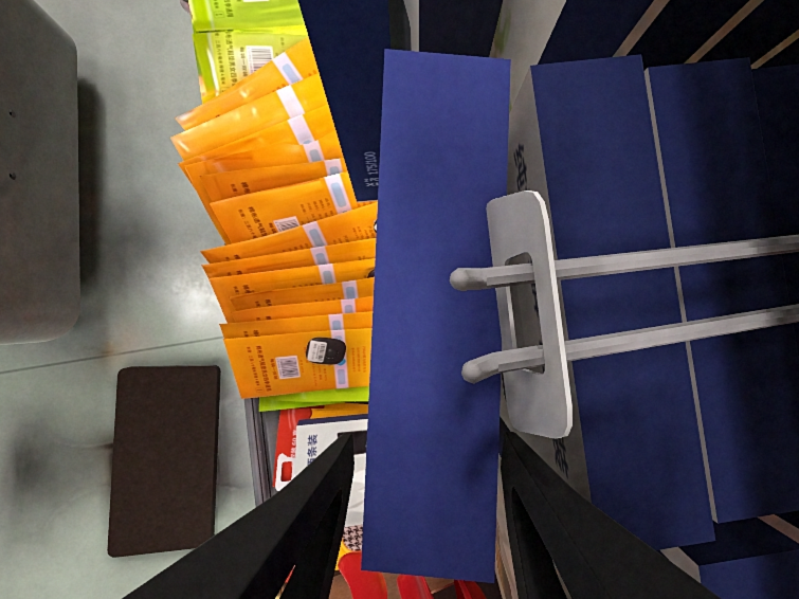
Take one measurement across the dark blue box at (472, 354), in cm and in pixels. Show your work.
Actual span ≈ 12.6 cm
Opposite edges: (462, 579), (486, 57)
Span in the image = √((486 − 462)² + (579 − 57)²) = 523 px
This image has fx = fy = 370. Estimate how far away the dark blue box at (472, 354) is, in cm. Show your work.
Depth = focal length × actual span / span in the image = 370 × 12.6 / 523 = 8.9 cm
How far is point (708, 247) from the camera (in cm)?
7.9
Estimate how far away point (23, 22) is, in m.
0.485
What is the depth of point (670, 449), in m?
0.092
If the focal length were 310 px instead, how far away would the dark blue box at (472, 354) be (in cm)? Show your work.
Depth = focal length × actual span / span in the image = 310 × 12.6 / 523 = 7.5 cm
